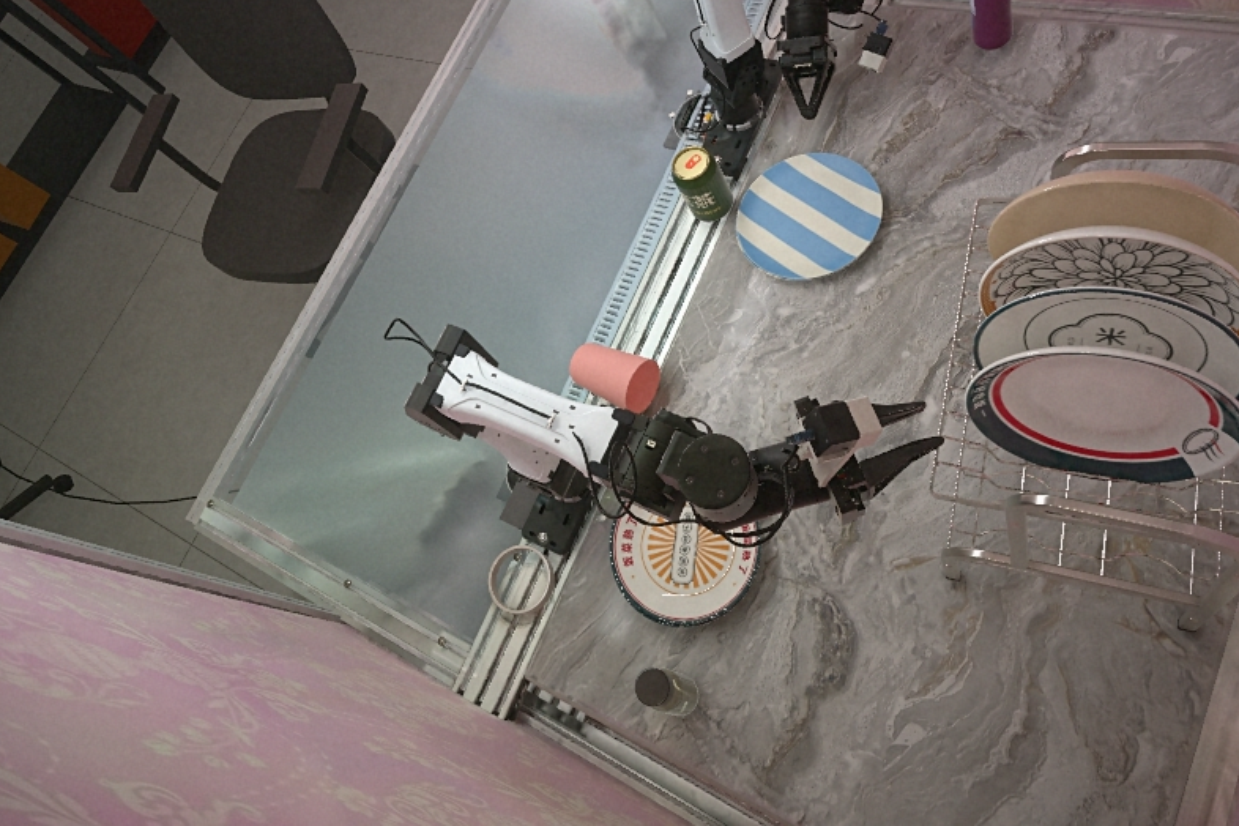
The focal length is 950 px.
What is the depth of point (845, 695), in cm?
108.6
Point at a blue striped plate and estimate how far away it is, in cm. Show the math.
Pixel: (792, 240)
Edges: (738, 215), (882, 215)
Span in pixels = 882 - 738 = 144 px
True span ≈ 20.2 cm
Distance = focal length · true span / span in pixels = 950 · 20.2 / 144 = 133.3 cm
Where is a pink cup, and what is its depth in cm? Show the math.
Pixel: (593, 361)
Edges: (571, 364), (657, 390)
Span in pixels = √((657 - 571)² + (390 - 364)²) = 90 px
True span ≈ 12.6 cm
Distance = focal length · true span / span in pixels = 950 · 12.6 / 90 = 133.0 cm
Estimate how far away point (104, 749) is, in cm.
56.8
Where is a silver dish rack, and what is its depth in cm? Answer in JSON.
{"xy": [1026, 500], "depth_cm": 73.3}
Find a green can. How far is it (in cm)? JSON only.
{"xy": [703, 175], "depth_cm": 132.6}
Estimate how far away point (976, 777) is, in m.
1.00
